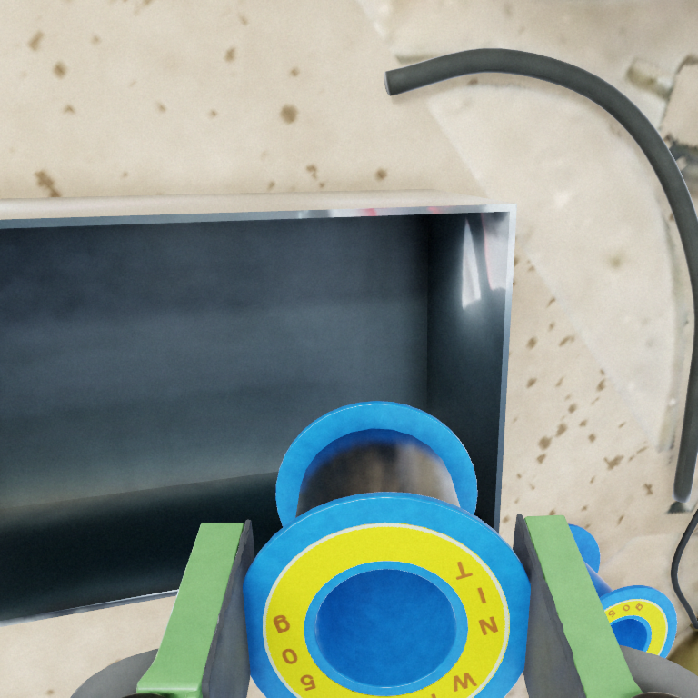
### ok so point x=134, y=538 and the blue solder spool located at x=373, y=515, which one is further away from the camera in this shot
Point x=134, y=538

### How far apart are point x=167, y=603 and the blue solder spool located at x=373, y=515 in real space, point to point?
16.0 centimeters

### camera-to-point x=167, y=603 minus camera-to-point x=145, y=114?
4.9 centimeters

### Any idea how far point x=125, y=167 is from point x=145, y=114?
1.6 centimeters

### Could you check if point x=693, y=580 is closer to the camera than 40 centimeters? (Y/N)
Y

### From where this photo was taken, how far away is point x=125, y=167?
18.2 centimeters

### point x=385, y=64 further from lens than point x=558, y=319
(Y/N)
N

